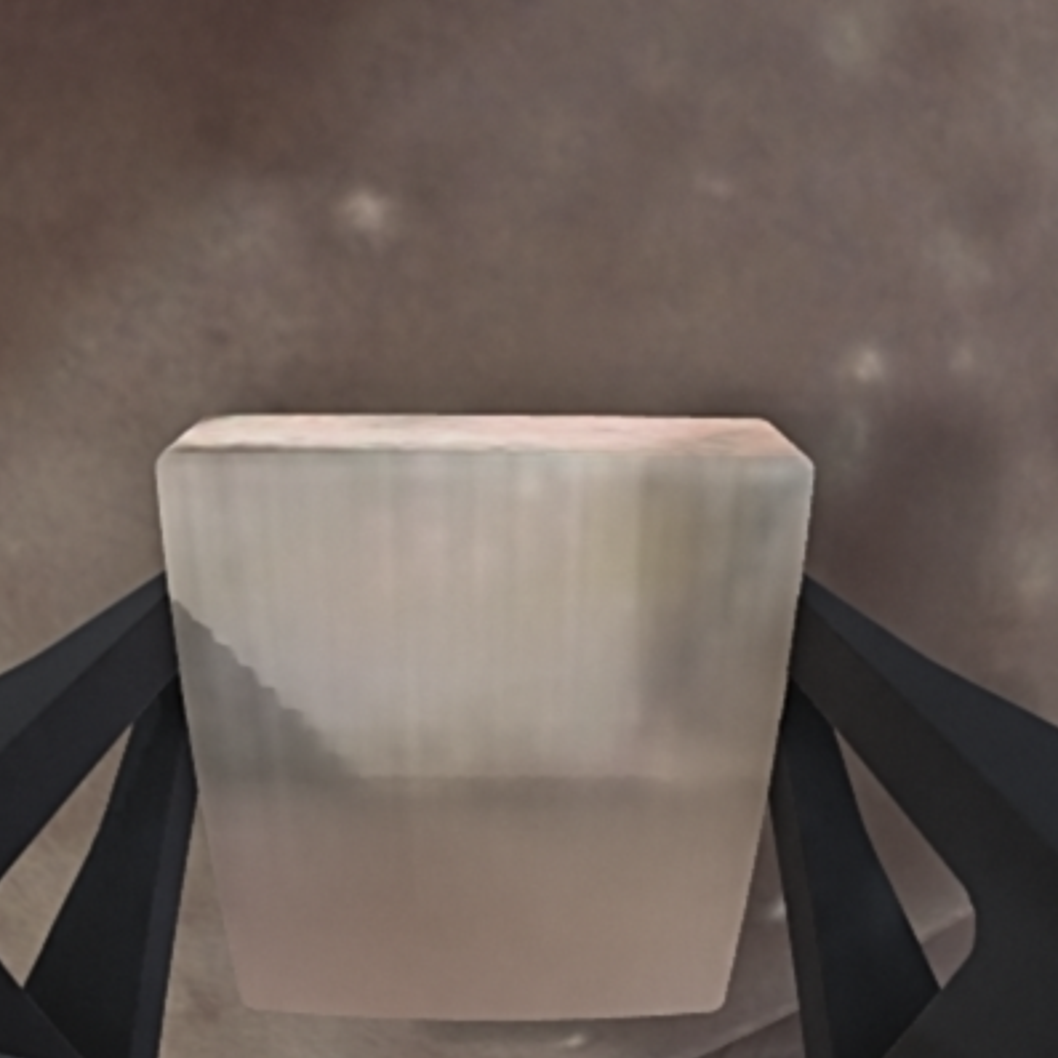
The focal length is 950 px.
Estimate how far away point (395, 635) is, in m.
0.102
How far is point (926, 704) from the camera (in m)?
0.074
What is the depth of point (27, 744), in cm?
6.8
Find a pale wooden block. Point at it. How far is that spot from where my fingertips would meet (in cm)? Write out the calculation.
Where the fingertips would meet: pixel (483, 601), depth ≈ 11.8 cm
Pale wooden block: pixel (443, 736), depth ≈ 10.6 cm
Ahead = object depth - fingertip depth = 10.6 - 11.8 = -1.2 cm
Right of the fingertips ≈ -0.4 cm
Down from the fingertips ≈ 1.4 cm
Distance = √(ahead² + right² + down²) = √((-1.2)² + (-0.4)² + 1.4²) = 1.9 cm
